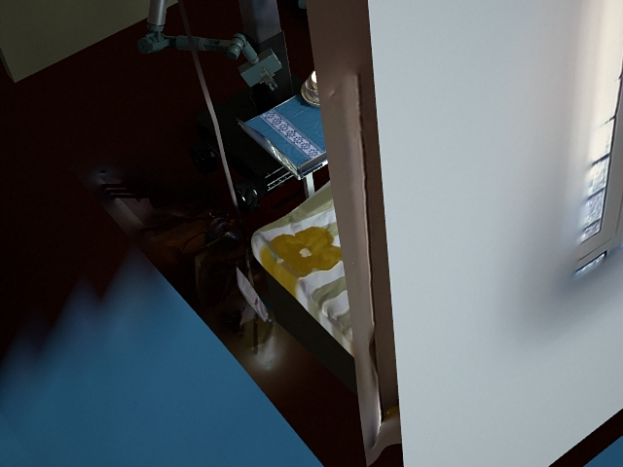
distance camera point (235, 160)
474 centimeters.
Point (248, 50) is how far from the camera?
392 centimeters.
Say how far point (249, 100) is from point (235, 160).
38 centimeters.
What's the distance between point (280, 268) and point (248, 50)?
85 centimeters.
